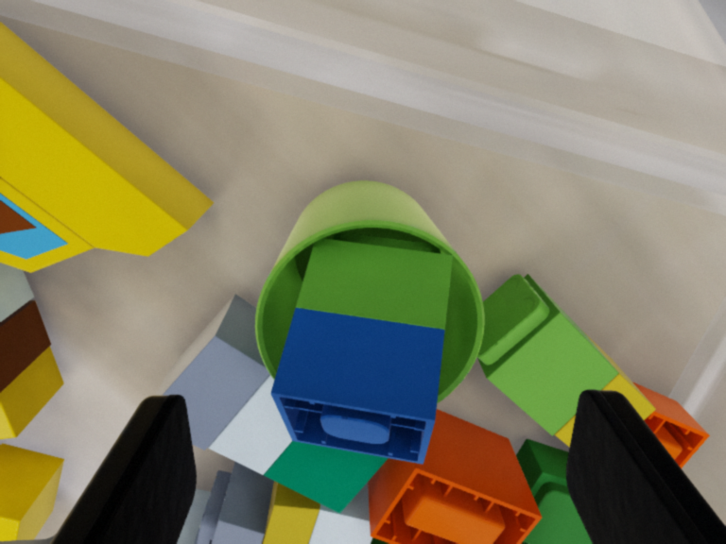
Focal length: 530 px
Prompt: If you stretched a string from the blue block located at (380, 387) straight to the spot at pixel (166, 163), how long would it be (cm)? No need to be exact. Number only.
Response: 11

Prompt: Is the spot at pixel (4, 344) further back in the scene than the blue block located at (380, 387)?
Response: yep

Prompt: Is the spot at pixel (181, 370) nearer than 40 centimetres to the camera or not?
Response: yep

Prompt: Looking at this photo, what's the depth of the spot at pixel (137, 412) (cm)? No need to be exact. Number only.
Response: 8

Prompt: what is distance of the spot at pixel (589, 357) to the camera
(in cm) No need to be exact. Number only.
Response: 16

